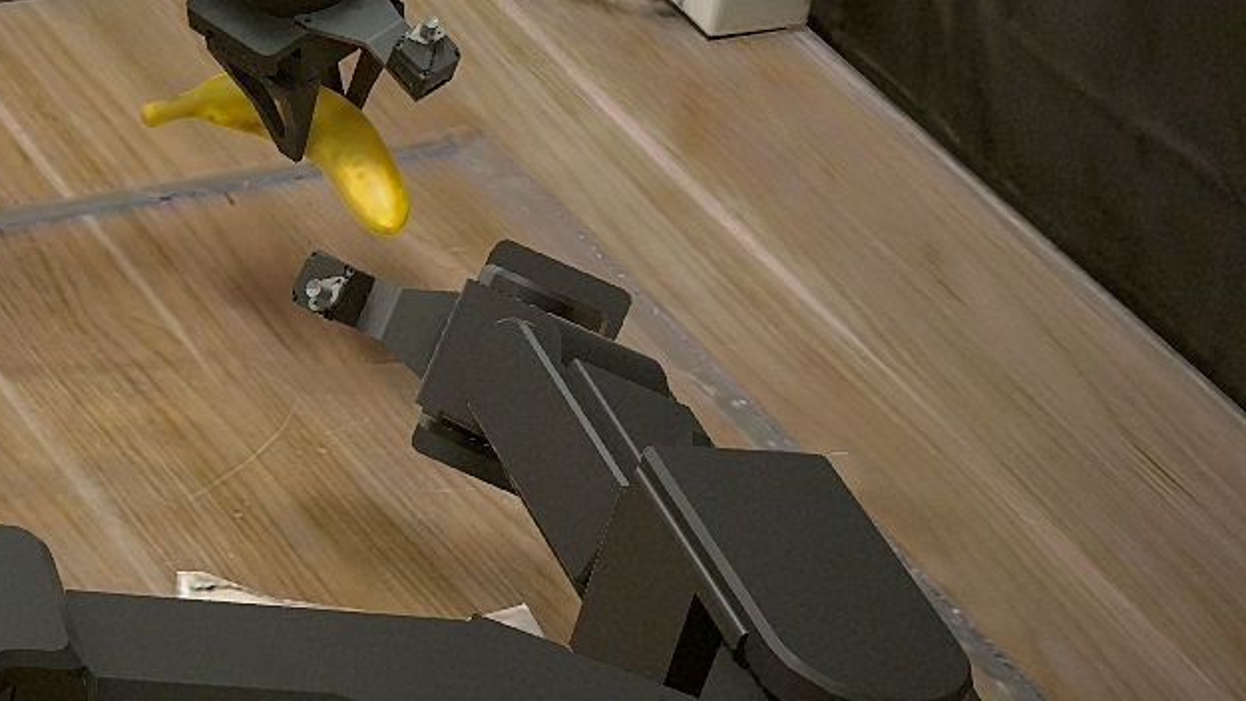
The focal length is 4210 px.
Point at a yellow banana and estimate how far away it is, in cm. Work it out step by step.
Position in the image: (337, 146)
Endpoints: (330, 183), (383, 140)
Size in the image = sqrt((383 - 330)^2 + (183 - 140)^2) = 68 px
True size: about 3.5 cm
Distance from the camera = focal length * true size / size in the image = 4210 * 3.5 / 68 = 216.7 cm
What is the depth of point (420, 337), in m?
1.852
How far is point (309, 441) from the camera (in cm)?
210.8
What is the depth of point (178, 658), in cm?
139.4
